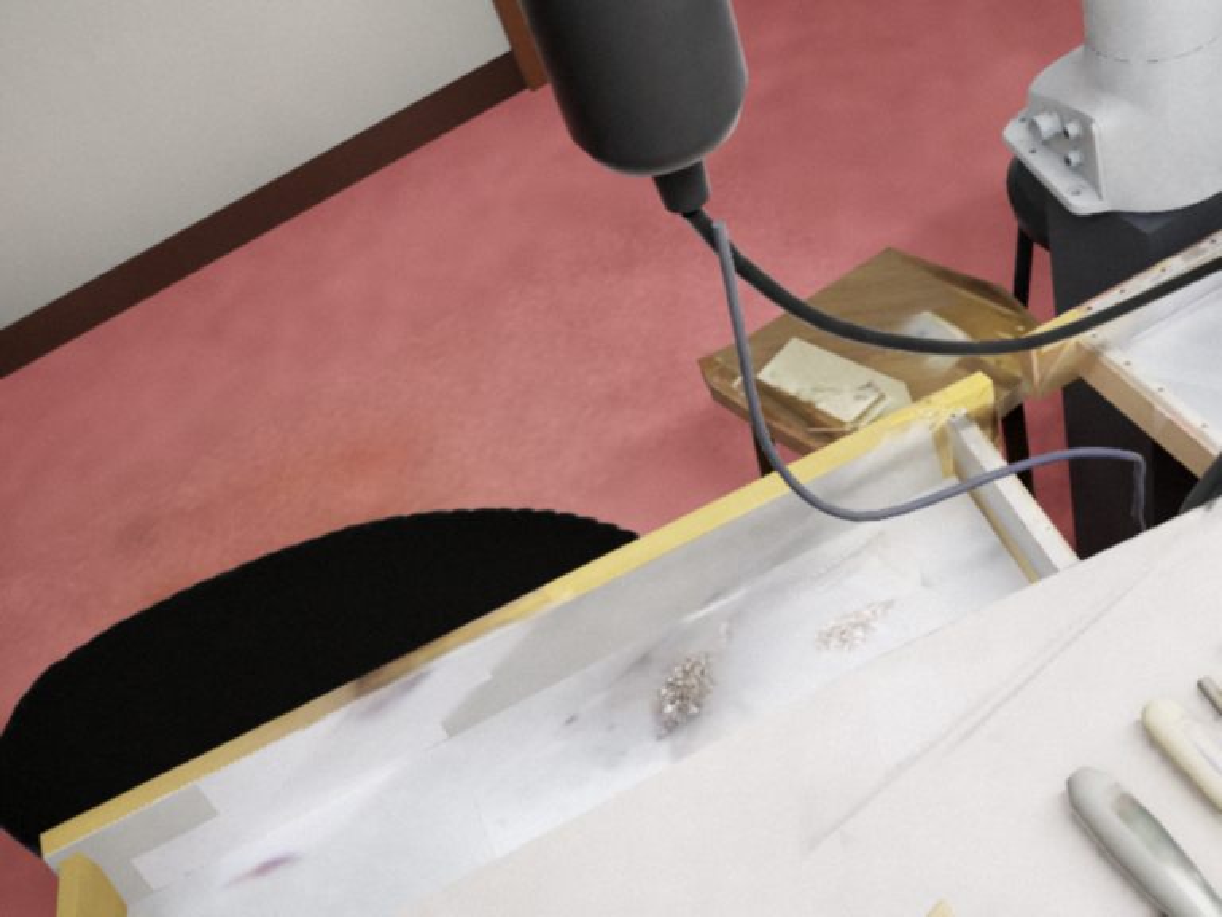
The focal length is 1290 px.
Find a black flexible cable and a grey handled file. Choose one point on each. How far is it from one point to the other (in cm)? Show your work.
Black flexible cable: at (1116, 311), depth ~ 95.9 cm
Grey handled file: at (1151, 857), depth ~ 59.4 cm
Difference in the image plane ~ 31.9 cm
Depth difference = 95.9 - 59.4 = 36.5 cm
Straight-line distance = sqrt(difference in the image plane**2 + depth difference**2) = sqrt(31.9**2 + 36.5**2) = 48.5 cm
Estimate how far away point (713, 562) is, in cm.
110.4
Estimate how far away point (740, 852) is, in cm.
67.8
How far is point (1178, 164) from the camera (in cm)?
110.1
